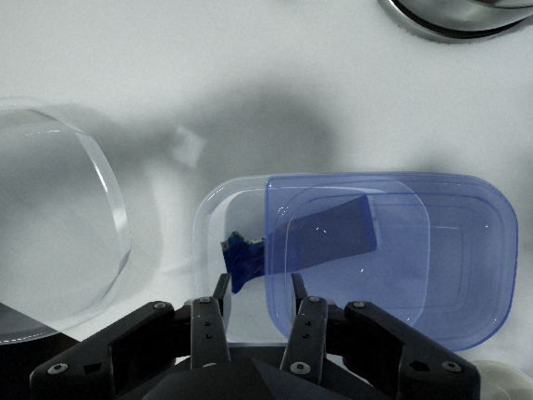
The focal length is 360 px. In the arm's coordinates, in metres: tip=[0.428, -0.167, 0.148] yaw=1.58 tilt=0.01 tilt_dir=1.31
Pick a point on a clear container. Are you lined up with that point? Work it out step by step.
Clear container: at (16, 234)
Going straight down, the gripper lands at: (261, 251)
Gap right in the picture ≈ -0.203 m
Gap up in the picture ≈ 0.011 m
Picture right, in the arm's axes = (cos(yaw), sin(yaw)) = (cos(1.58), sin(1.58)) = (-0.009, 1.000)
Picture up, in the arm's axes = (-sin(yaw), cos(yaw)) = (-1.000, -0.009)
Move = gap right * picture right + gap up * picture up = -0.203 * (-0.009, 1.000) + 0.011 * (-1.000, -0.009) = (-0.009, -0.203) m
Target = tip + move = (0.428, -0.167) + (-0.009, -0.203) = (0.419, -0.370) m
Length of the move = sqrt((-0.009)^2 + (-0.203)^2) = 0.203 m
Lined up (within 0.02 m)? 0.203 >= 0.02, so no
